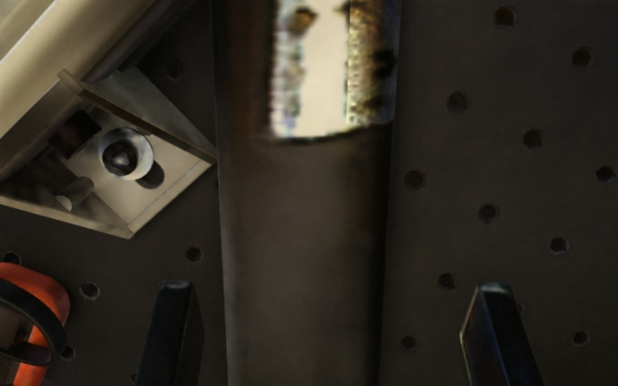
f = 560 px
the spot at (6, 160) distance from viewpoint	4.8 inches
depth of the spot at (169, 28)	5.7 inches
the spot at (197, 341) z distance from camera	4.9 inches
